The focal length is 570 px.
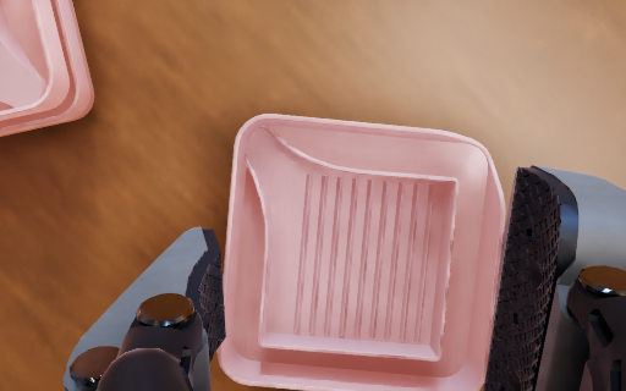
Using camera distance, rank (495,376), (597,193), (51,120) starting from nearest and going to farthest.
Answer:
(597,193) → (495,376) → (51,120)

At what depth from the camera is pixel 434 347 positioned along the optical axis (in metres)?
0.133

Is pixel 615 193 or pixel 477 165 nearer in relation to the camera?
pixel 615 193

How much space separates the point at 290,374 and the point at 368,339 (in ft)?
0.066

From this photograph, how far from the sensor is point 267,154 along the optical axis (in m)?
0.134

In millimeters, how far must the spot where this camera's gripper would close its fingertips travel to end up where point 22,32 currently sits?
96

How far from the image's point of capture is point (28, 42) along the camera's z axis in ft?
0.457

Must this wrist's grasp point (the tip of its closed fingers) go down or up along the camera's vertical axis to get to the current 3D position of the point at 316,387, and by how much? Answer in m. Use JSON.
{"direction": "down", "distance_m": 0.031}

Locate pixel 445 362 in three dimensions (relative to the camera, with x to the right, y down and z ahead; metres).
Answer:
(0.032, 0.041, 0.140)

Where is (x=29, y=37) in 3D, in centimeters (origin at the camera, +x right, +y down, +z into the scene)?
(-6.9, -3.8, 13.9)

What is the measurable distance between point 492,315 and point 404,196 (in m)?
0.033

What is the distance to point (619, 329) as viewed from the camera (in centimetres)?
6.9

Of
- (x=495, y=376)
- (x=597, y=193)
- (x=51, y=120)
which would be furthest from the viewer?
(x=51, y=120)

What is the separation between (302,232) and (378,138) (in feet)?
0.093

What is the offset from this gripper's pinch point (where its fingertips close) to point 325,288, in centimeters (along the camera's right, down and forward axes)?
(-0.7, 1.0, -0.1)

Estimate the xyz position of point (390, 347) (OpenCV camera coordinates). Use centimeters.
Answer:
(1.8, 3.5, 13.4)

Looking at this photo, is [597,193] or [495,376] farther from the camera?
[495,376]

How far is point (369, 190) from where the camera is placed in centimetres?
13.3

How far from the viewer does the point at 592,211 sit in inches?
3.53

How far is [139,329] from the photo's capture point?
0.076m

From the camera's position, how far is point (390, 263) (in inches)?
5.35

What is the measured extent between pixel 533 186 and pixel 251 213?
64mm

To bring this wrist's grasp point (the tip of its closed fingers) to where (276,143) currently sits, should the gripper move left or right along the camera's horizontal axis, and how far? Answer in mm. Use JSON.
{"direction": "left", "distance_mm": 18}

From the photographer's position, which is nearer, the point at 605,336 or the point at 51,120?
the point at 605,336

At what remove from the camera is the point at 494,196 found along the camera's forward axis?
0.430 feet

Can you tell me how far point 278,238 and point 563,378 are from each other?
2.77 inches
